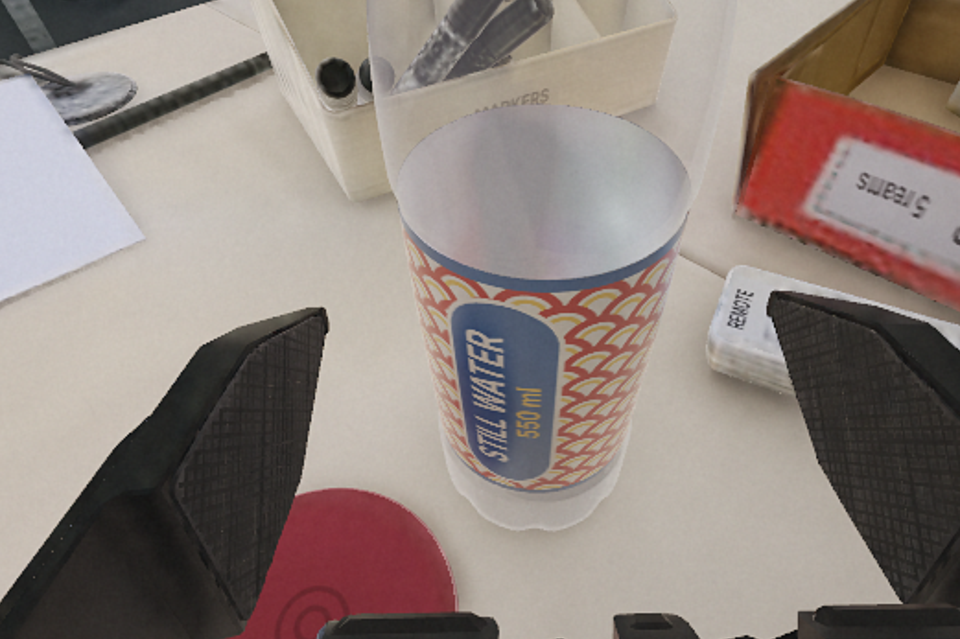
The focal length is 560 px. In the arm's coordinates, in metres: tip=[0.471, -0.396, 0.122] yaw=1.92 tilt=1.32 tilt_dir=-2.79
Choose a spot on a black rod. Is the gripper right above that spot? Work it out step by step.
Black rod: at (255, 67)
Where the gripper would land: (540, 451)
Offset right in the picture ≈ -0.188 m
Offset up in the picture ≈ 0.339 m
Picture right, in the arm's axes = (cos(yaw), sin(yaw)) = (cos(1.92), sin(1.92)) = (-0.342, 0.940)
Picture up, in the arm's axes = (-sin(yaw), cos(yaw)) = (-0.940, -0.342)
Move = offset right × picture right + offset up × picture up = -0.188 × (-0.342, 0.940) + 0.339 × (-0.940, -0.342) = (-0.254, -0.293) m
Target = tip + move = (0.471, -0.396) + (-0.254, -0.293) = (0.217, -0.689) m
Distance to move = √((-0.254)² + (-0.293)²) = 0.388 m
Lined up (within 0.02 m)? 0.388 ≥ 0.02, so no
